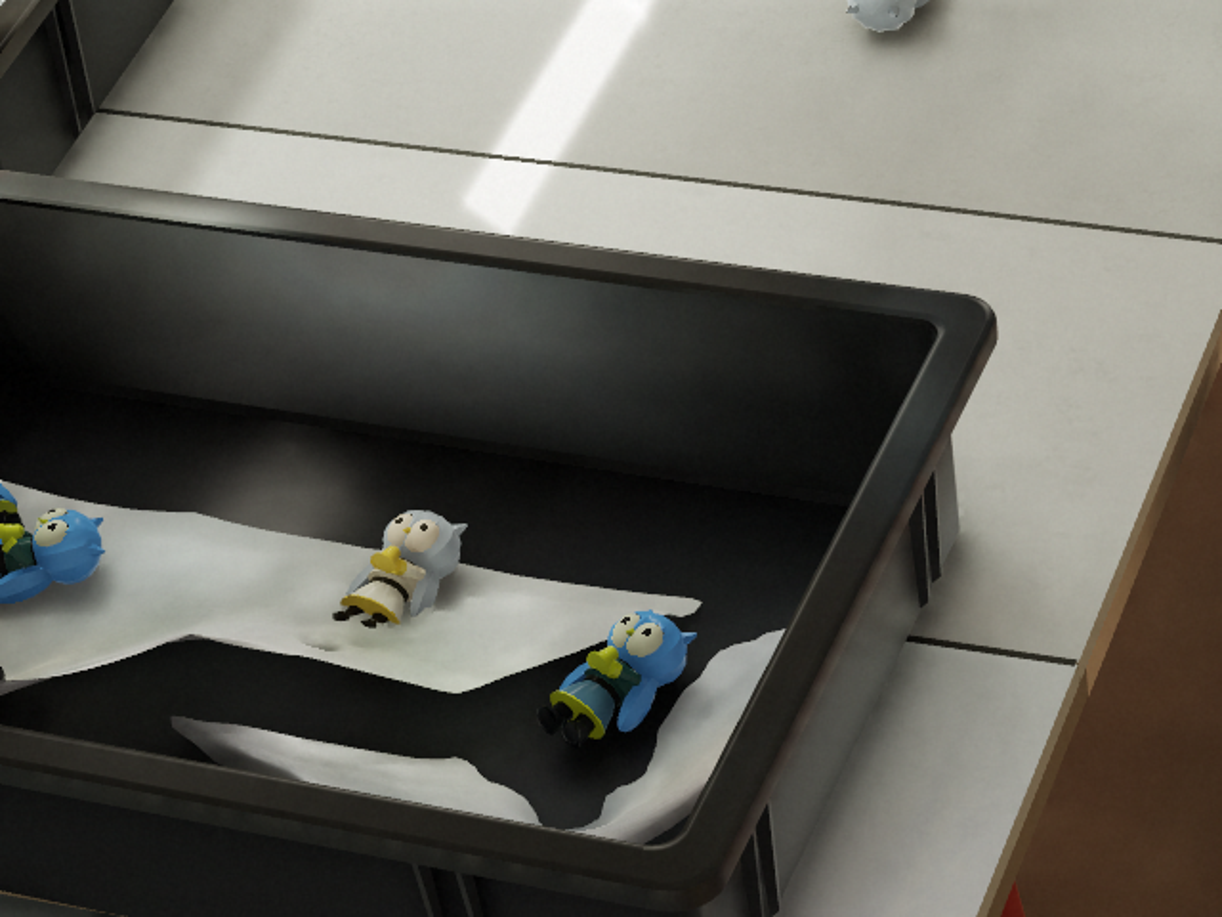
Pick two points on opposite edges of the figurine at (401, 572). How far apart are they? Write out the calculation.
Real span: about 2.8 cm
Endpoints: (372, 555), (437, 594)
Span in pixels = sqrt((437 - 372)^2 + (594 - 555)^2) = 76 px
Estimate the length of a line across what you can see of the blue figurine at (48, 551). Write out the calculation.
Real span: about 2.5 cm
Endpoints: (39, 517), (57, 582)
Span in pixels = sqrt((57 - 39)^2 + (582 - 517)^2) = 67 px
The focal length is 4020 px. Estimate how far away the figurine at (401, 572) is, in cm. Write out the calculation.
Distance = focal length * real span / span in pixels = 4020 * 2.8 / 76 = 148.1 cm
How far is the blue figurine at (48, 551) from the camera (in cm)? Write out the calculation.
Distance = focal length * real span / span in pixels = 4020 * 2.5 / 67 = 150.0 cm
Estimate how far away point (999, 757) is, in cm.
136.6
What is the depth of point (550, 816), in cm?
136.9
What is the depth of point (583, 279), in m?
1.462
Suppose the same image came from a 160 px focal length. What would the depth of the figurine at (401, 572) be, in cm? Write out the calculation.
Distance = focal length * real span / span in pixels = 160 * 2.8 / 76 = 5.9 cm
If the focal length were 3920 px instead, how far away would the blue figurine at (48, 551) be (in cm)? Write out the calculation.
Distance = focal length * real span / span in pixels = 3920 * 2.5 / 67 = 146.3 cm
